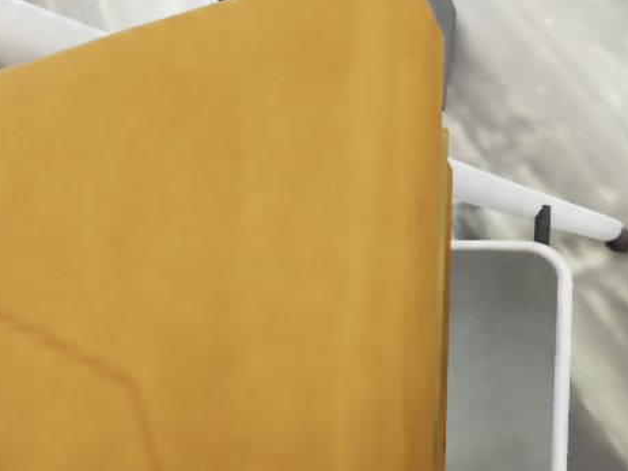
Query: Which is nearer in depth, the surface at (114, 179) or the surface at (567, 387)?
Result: surface at (114, 179)
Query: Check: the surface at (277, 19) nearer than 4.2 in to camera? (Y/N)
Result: Y
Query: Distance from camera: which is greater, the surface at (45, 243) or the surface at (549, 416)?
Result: surface at (549, 416)
